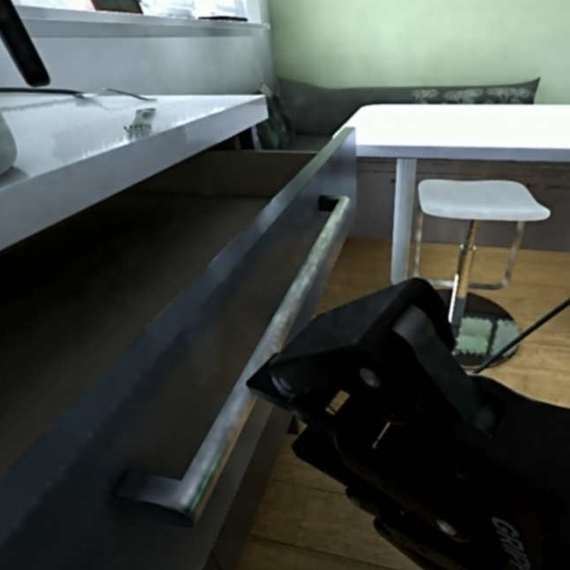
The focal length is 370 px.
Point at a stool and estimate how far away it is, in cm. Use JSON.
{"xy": [470, 319], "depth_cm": 151.3}
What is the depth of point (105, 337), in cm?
35.1
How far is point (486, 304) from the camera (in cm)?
159.4
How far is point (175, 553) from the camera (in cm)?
19.4
